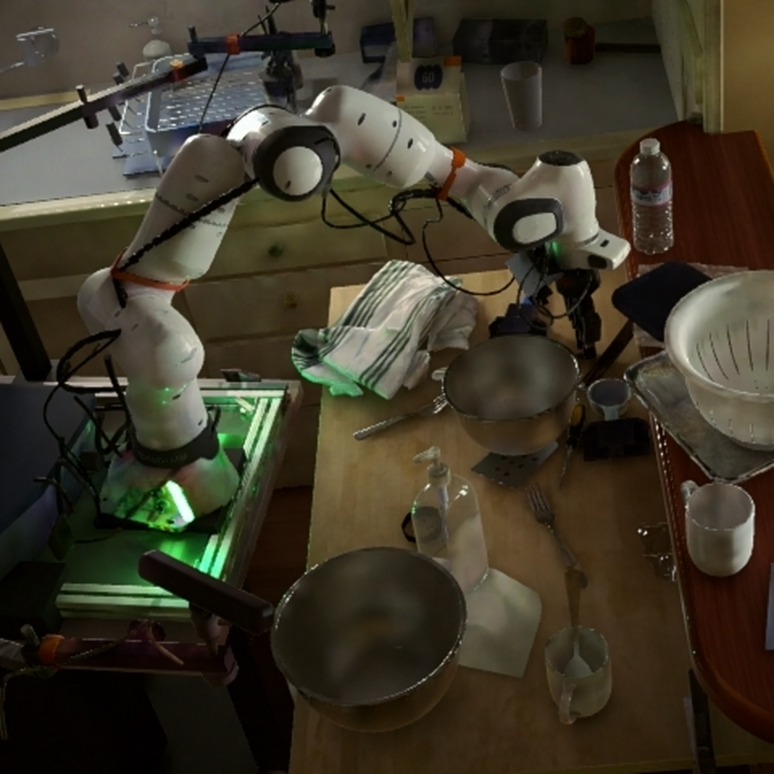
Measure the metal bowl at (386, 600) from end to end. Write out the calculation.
Actual span ≈ 25.4 cm
Opposite edges: (306, 702), (443, 565)
Apparent span = √((443 − 306)² + (702 − 565)²) = 194 px
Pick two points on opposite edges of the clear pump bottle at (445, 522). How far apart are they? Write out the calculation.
Actual span ≈ 9.5 cm
Opposite edges: (414, 529), (480, 516)
Apparent span = √((480 − 414)² + (529 − 516)²) = 67 px
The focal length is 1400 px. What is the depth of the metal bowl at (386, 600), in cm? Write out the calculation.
Distance = focal length × actual span ÷ apparent span = 1400 × 25.4 ÷ 194 = 183.3 cm
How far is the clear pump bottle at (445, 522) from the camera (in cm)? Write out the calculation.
Distance = focal length × actual span ÷ apparent span = 1400 × 9.5 ÷ 67 = 198.5 cm
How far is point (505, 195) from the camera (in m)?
2.133
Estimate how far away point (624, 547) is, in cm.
202.3
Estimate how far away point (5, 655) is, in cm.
154.5
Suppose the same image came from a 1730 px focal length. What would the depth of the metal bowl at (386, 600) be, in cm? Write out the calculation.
Distance = focal length × actual span ÷ apparent span = 1730 × 25.4 ÷ 194 = 226.5 cm
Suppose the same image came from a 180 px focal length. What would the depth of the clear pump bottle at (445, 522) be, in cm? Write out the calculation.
Distance = focal length × actual span ÷ apparent span = 180 × 9.5 ÷ 67 = 25.5 cm
